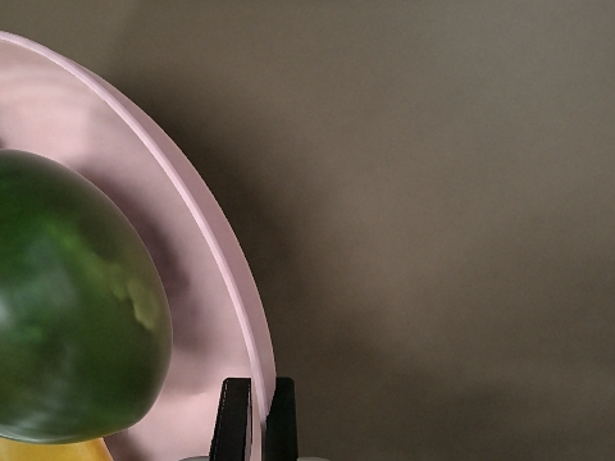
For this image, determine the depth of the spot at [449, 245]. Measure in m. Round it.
0.16 meters.
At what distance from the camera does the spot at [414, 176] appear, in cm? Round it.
16 centimeters.
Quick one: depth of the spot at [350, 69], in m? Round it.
0.16 meters.
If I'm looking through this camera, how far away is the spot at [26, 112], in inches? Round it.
7 inches.
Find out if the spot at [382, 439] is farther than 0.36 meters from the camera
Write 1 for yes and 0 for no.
0
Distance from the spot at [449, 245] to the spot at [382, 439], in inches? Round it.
3 inches.
